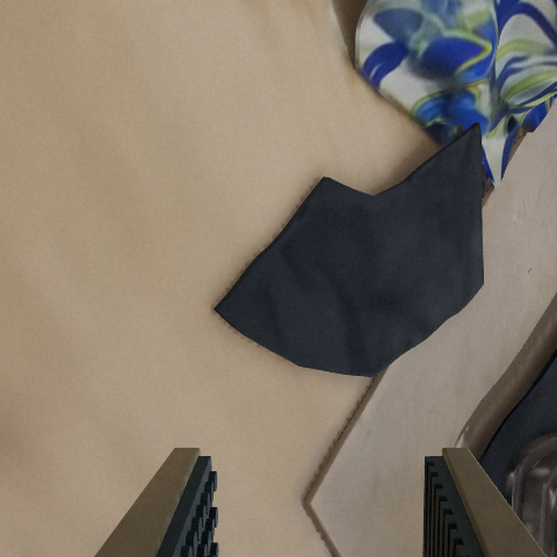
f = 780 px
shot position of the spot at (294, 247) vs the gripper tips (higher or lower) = higher
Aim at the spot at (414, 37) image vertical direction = up
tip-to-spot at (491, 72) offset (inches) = right by 2.6, then up by 3.6, then forward by 7.8
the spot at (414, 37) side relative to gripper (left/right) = right
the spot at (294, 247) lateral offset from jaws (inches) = left by 0.3
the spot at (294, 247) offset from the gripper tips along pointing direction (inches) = 4.9
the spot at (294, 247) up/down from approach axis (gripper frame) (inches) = up by 1.2
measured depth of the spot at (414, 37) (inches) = 10.5
